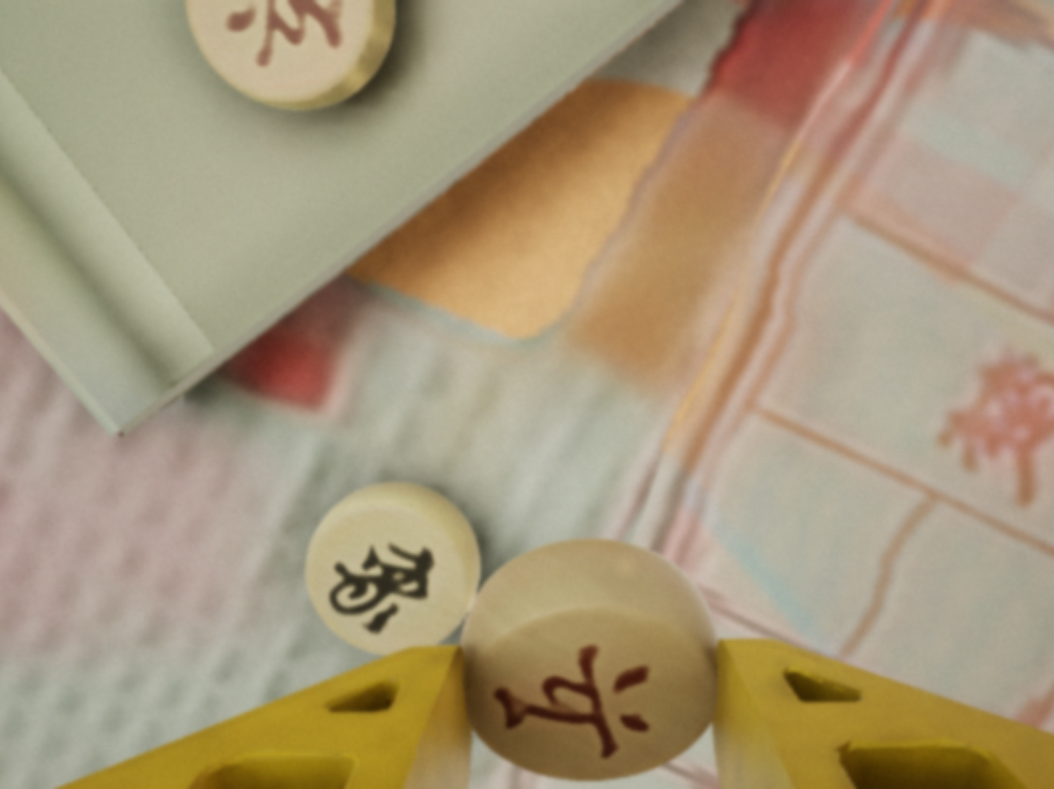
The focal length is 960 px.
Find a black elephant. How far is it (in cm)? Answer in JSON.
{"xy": [402, 562], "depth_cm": 14.3}
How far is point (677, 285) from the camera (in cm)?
13.7
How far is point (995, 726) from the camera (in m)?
0.071
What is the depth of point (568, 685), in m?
0.092
